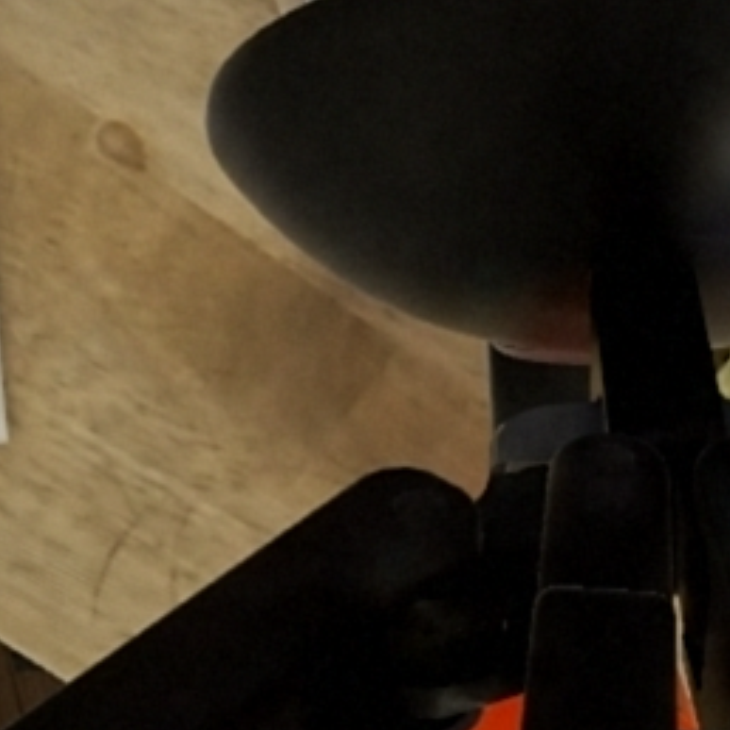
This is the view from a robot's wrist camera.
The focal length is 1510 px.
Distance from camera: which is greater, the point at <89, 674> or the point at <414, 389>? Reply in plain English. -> I think the point at <414, 389>.
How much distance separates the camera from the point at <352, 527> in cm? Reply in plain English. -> I'd estimate 14.2 centimeters.
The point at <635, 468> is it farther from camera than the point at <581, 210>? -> no
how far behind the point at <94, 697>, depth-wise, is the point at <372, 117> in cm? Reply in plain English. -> Roughly 4.8 centimeters farther from the camera.
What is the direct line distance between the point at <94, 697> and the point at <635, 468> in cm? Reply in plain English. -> roughly 5.4 centimeters
